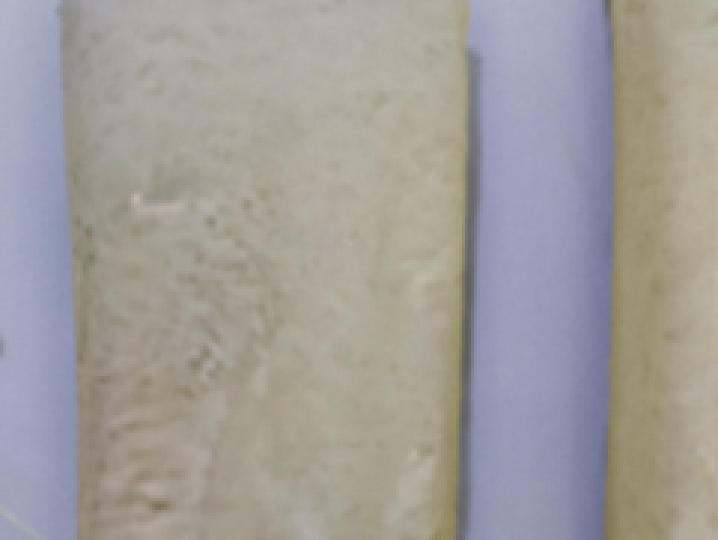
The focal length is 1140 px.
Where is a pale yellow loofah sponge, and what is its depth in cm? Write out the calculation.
Pixel: (278, 114)
Endpoints: (78, 381), (461, 381)
Apparent size = 461 - 78 = 383 px
Physical size: about 5.7 cm
Depth = focal length * physical size / apparent size = 1140 * 5.7 / 383 = 17.0 cm
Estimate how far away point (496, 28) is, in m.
0.206
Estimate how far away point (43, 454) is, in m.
0.201
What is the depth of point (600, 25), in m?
0.206
